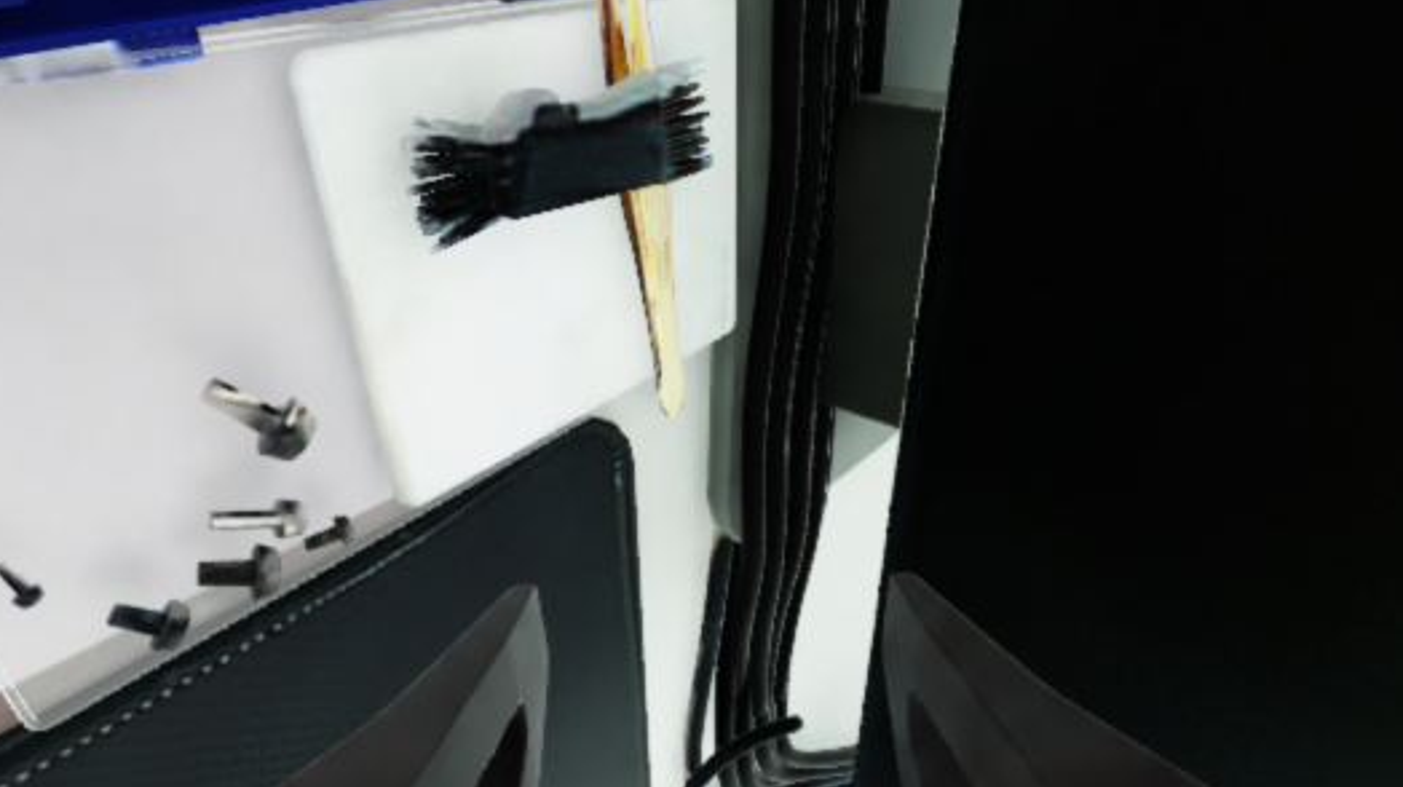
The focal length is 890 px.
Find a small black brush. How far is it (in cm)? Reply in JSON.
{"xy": [510, 156], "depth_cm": 11.3}
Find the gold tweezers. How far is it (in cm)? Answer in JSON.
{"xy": [649, 250], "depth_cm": 15.1}
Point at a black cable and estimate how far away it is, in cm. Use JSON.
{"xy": [718, 542], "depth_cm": 22.4}
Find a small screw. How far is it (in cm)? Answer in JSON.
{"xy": [285, 424], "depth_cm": 11.1}
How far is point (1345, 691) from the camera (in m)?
0.114
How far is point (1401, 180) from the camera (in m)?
0.086
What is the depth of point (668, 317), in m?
0.163
